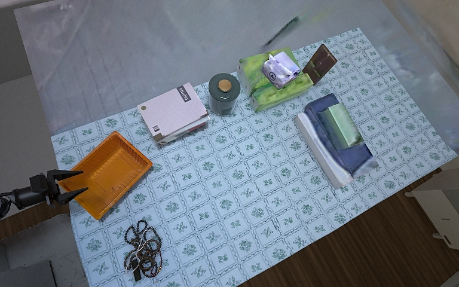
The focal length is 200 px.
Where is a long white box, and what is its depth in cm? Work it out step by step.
Position in the image: (326, 159)
Edges: (300, 112), (344, 185)
Size in the image = √((344 − 300)² + (185 − 112)²) = 85 px
Actual size ≈ 35.8 cm
Depth = focal length × actual size ÷ size in the image = 200 × 35.8 ÷ 85 = 84.2 cm
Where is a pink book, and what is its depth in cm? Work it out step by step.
Position in the image: (169, 106)
Edges: (146, 123), (198, 97)
Size in the image = √((198 − 146)² + (123 − 97)²) = 58 px
Actual size ≈ 23.2 cm
Depth = focal length × actual size ÷ size in the image = 200 × 23.2 ÷ 58 = 80.0 cm
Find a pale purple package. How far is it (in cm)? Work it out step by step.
Position in the image: (278, 75)
Edges: (269, 57), (291, 81)
Size in the image = √((291 − 269)² + (81 − 57)²) = 33 px
Actual size ≈ 14.1 cm
Depth = focal length × actual size ÷ size in the image = 200 × 14.1 ÷ 33 = 85.5 cm
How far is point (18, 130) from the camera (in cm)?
127.2
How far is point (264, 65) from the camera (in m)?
0.877
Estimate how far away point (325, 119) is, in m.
0.922
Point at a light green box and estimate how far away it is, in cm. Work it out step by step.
Position in the image: (345, 122)
Edges: (332, 105), (354, 145)
Size in the image = √((354 − 332)² + (145 − 105)²) = 46 px
Actual size ≈ 19.1 cm
Depth = focal length × actual size ÷ size in the image = 200 × 19.1 ÷ 46 = 83.0 cm
